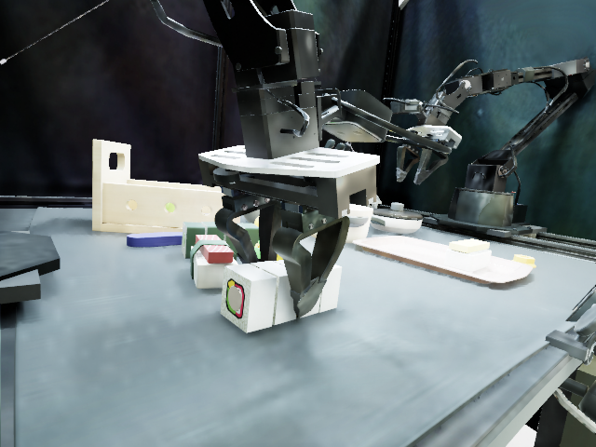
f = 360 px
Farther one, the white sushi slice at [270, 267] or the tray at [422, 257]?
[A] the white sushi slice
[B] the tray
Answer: B
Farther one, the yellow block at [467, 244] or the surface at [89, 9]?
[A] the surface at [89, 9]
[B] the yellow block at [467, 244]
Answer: A
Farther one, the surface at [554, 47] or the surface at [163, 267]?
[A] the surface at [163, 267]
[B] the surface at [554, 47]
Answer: B
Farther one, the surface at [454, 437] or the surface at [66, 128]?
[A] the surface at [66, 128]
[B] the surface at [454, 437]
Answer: A
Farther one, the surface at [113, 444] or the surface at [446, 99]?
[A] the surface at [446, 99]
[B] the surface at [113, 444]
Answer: A
